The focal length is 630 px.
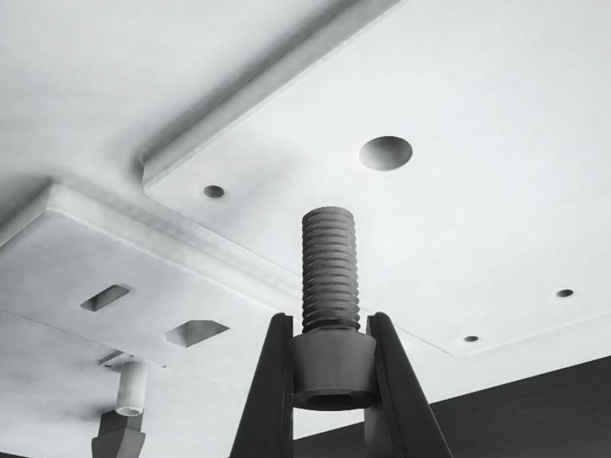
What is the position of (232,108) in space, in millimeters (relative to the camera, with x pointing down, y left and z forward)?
(-19, 12, 102)

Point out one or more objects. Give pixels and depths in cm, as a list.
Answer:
- gray screw (328, 250): 9.1 cm
- gray angular block (124, 439): 23.0 cm

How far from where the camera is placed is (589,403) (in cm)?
25.8

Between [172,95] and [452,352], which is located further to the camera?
[452,352]

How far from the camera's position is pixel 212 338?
0.554 feet

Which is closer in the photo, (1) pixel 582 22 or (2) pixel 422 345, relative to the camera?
(1) pixel 582 22

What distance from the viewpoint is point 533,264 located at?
0.453 feet

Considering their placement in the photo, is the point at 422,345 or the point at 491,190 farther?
the point at 422,345

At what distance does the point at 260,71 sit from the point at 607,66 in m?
0.05

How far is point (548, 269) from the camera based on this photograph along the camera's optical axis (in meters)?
0.14

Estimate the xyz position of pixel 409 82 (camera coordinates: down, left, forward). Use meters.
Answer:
(-0.022, -0.015, 0.094)

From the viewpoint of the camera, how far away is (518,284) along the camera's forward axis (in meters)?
0.15

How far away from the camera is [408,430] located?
7.3 cm

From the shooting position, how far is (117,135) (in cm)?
11.4

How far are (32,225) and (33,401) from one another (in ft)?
0.45

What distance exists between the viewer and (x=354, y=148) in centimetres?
10.6

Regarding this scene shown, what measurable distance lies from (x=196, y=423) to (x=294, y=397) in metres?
0.19

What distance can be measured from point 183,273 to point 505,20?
0.09 metres
